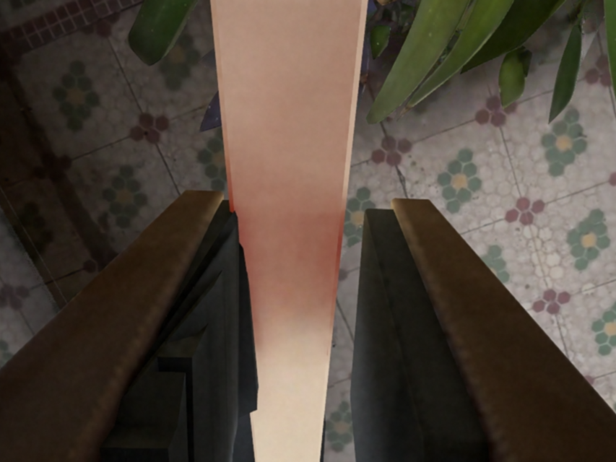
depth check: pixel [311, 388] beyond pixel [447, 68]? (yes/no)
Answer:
No.
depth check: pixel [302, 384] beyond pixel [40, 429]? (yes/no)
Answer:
Yes.
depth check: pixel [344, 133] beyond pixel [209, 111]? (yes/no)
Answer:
No.
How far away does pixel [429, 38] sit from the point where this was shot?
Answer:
Approximately 38.8 cm.
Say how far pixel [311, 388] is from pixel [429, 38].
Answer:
Approximately 36.0 cm.
